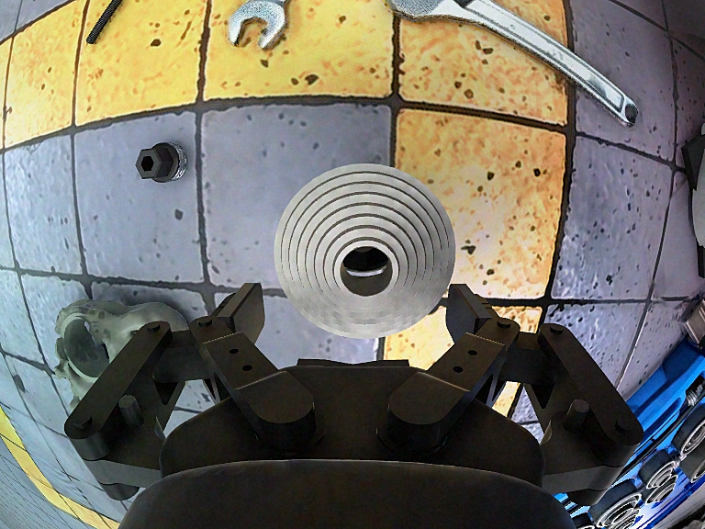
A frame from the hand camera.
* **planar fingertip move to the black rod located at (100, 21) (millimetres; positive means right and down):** (-238, -220)
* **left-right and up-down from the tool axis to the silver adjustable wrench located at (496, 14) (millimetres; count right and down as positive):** (+109, -189)
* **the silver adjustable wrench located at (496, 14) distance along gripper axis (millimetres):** 101
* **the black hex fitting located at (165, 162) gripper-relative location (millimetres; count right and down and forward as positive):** (-140, -69, +78)
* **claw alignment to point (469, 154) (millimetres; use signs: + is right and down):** (+87, -70)
